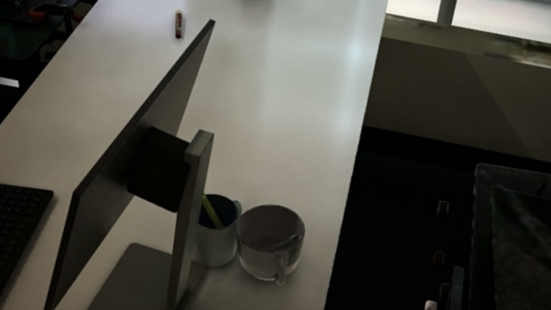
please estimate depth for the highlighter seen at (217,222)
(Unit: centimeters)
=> 175 cm
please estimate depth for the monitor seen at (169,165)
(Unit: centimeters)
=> 140 cm
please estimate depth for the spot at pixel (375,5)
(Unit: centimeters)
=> 257 cm
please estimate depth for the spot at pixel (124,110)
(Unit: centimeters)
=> 210 cm
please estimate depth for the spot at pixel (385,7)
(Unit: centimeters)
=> 256 cm
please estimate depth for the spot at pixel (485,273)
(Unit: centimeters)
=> 187 cm
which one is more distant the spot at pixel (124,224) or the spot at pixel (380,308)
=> The spot at pixel (380,308)
